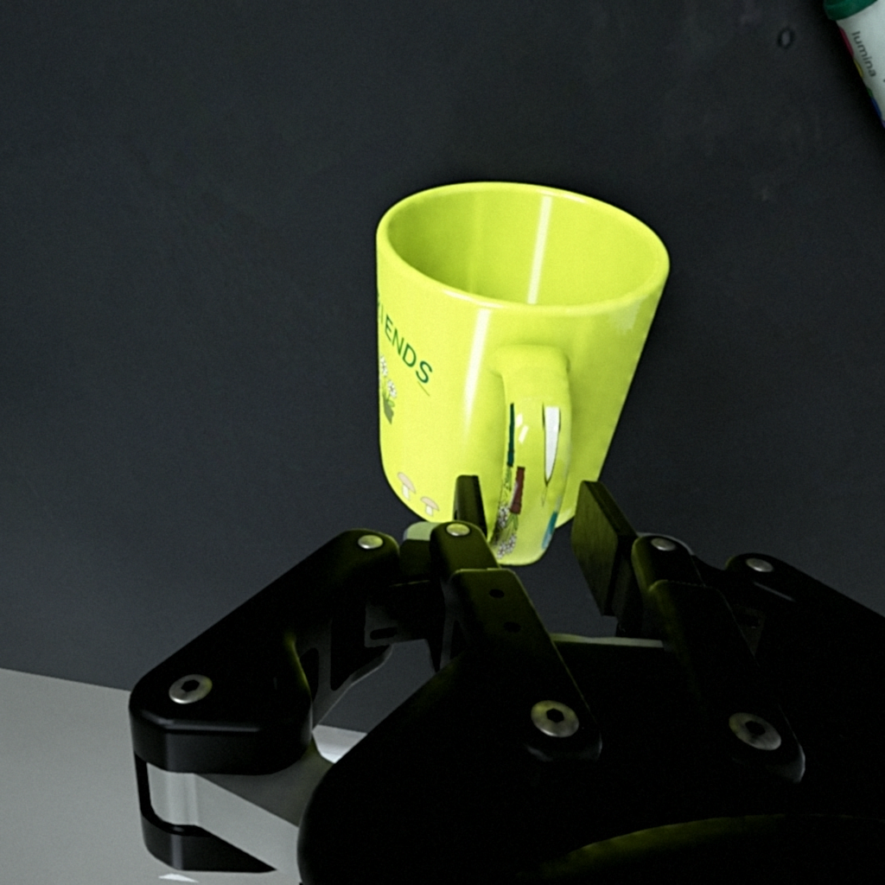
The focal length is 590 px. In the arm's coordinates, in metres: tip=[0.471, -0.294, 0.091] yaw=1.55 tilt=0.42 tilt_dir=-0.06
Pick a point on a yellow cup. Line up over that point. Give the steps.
Yellow cup: pixel (554, 291)
Where the gripper would land: (522, 474)
Error right in the image ≈ 0.013 m
Error up in the image ≈ 0.022 m
Image right, in the arm's axes = (cos(yaw), sin(yaw)) = (cos(1.55), sin(1.55)) = (0.021, 1.000)
Image up, in the arm's axes = (-sin(yaw), cos(yaw)) = (-1.000, 0.021)
Move = error right * image right + error up * image up = 0.013 * (0.021, 1.000) + 0.022 * (-1.000, 0.021) = (-0.022, 0.013) m
Goal = tip + move = (0.471, -0.294) + (-0.022, 0.013) = (0.449, -0.281) m
Length of the move = sqrt((-0.022)^2 + 0.013^2) = 0.026 m
Lined up before the move (within 0.02 m)? 0.026 >= 0.02, so no
